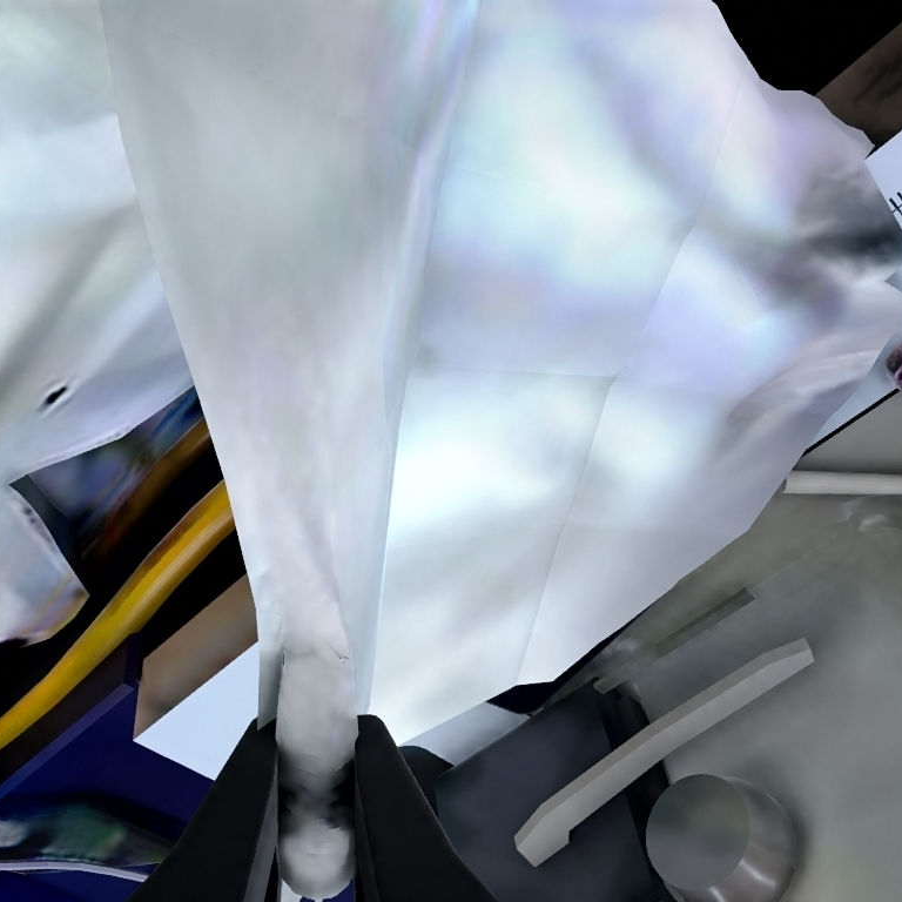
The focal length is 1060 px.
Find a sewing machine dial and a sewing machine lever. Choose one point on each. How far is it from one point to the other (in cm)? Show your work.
Sewing machine dial: at (728, 814), depth ≈ 41.0 cm
Sewing machine lever: at (709, 708), depth ≈ 44.7 cm
Difference in the image plane ≈ 3.2 cm
Depth difference = 44.7 − 41.0 = 3.7 cm
Distance = √(difference in the image plane² + depth difference²) = √(3.2² + 3.7²) = 4.9 cm
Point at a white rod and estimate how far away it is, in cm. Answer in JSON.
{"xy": [859, 482], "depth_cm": 46.2}
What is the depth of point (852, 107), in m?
0.401
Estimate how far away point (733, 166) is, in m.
0.359
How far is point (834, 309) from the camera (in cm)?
40.4
